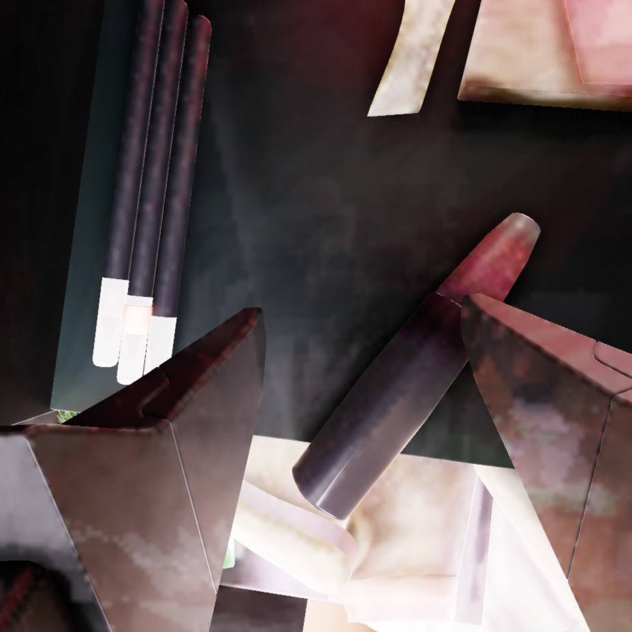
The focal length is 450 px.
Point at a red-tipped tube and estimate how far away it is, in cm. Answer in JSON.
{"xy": [435, 357], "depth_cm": 13.4}
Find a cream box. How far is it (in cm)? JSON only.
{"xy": [515, 52], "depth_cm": 14.8}
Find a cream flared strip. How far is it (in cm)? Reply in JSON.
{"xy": [434, 3], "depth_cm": 13.9}
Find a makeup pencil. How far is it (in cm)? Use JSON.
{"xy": [154, 199], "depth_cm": 15.6}
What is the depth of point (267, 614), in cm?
56.5
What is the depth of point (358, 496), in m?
0.136
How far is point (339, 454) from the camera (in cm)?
13.3
